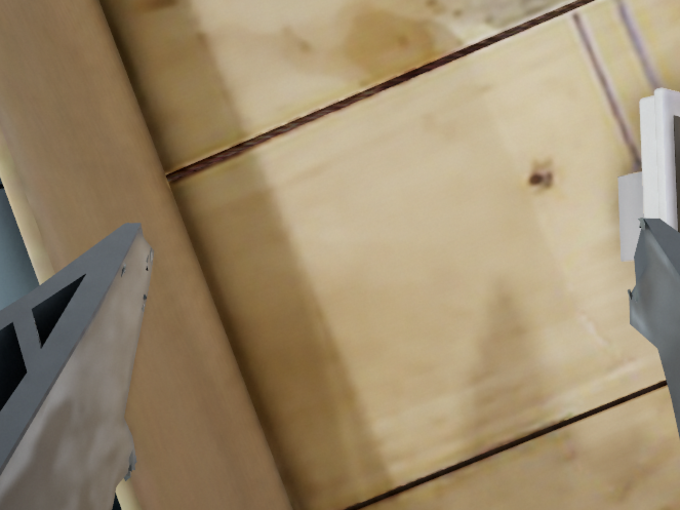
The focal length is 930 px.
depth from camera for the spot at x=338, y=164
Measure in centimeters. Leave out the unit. 27.5
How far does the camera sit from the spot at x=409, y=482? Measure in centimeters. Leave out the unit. 26.7
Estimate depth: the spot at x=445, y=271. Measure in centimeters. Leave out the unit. 27.0
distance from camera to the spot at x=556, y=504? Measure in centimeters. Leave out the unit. 26.2
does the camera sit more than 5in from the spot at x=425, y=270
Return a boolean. true
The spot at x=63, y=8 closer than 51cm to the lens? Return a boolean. true
